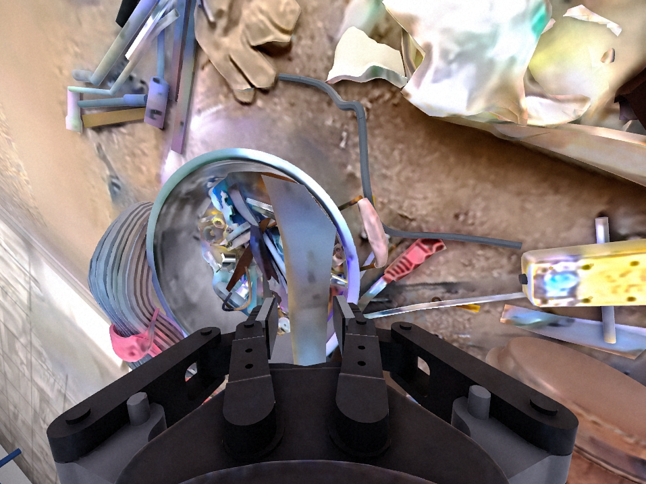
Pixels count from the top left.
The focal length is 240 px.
Operator: How far forward along the approach axis does the cream jagged scrap at pixel (362, 49) sit relative to the gripper's fingertips? A rough figure will do.
Robot: 22 centimeters
Operator: Move the end effector until it points at the cream jagged scrap at pixel (362, 49) — how far in each direction, sideways and vertical? A rough figure will do.
Robot: Right by 8 centimeters; up by 28 centimeters
